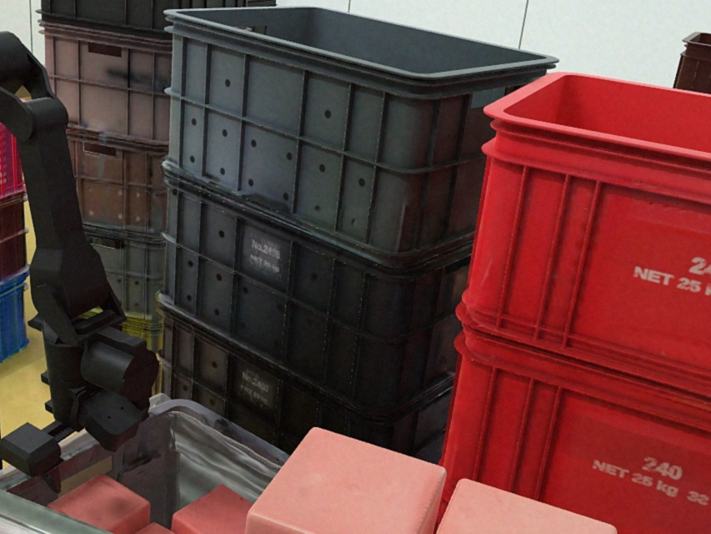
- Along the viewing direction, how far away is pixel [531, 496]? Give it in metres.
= 1.03
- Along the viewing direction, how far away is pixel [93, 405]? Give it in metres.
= 0.96
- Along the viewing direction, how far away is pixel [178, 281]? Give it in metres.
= 1.45
